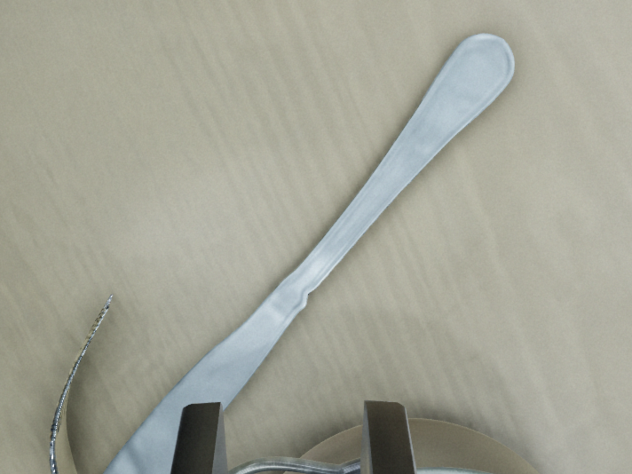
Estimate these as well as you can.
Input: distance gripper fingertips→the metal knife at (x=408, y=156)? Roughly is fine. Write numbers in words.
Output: Five inches
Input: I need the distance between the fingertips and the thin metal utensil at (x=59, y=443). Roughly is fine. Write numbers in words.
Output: Five inches
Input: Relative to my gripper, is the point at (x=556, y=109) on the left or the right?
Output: Right
